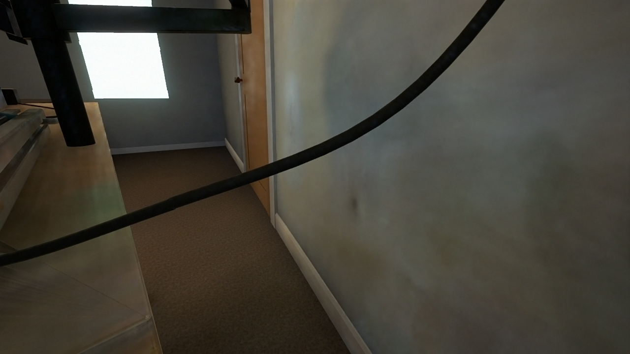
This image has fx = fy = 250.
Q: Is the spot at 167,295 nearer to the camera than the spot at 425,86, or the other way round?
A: The spot at 425,86
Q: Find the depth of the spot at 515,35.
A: 0.361 meters
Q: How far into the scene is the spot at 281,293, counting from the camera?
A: 1.170 meters
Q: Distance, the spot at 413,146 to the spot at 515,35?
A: 0.246 meters
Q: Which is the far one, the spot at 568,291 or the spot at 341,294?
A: The spot at 341,294
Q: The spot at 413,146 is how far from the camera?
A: 0.553 meters
